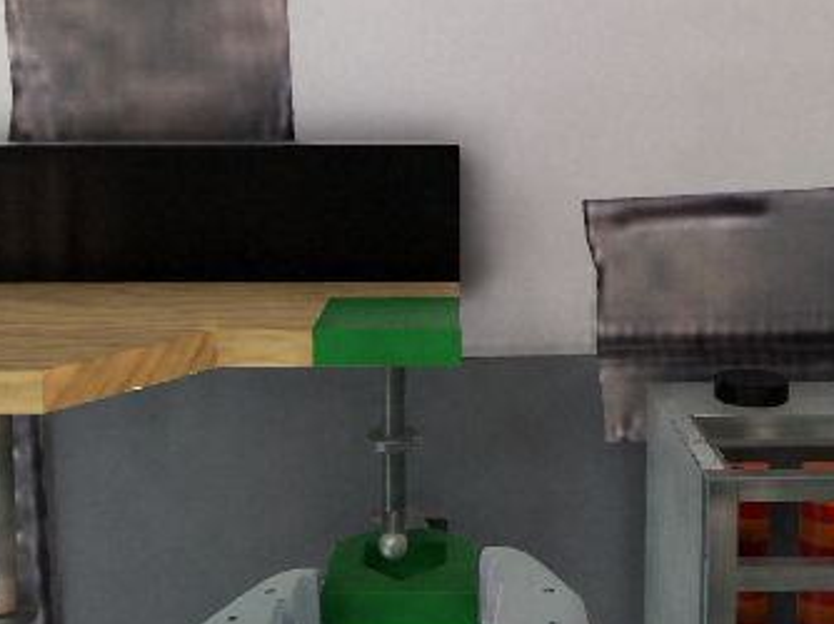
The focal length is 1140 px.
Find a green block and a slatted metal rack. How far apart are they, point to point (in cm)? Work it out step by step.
Green block: at (448, 570), depth ≈ 18.1 cm
Slatted metal rack: at (715, 562), depth ≈ 17.5 cm
Gap across the image ≈ 4.1 cm
Depth gap = 18.1 − 17.5 = 0.6 cm
Distance = √(gap across the image² + depth gap²) = √(4.1² + 0.6²) = 4.1 cm
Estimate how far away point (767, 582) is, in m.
0.176
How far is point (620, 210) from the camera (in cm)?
22.9
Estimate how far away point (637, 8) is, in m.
0.226
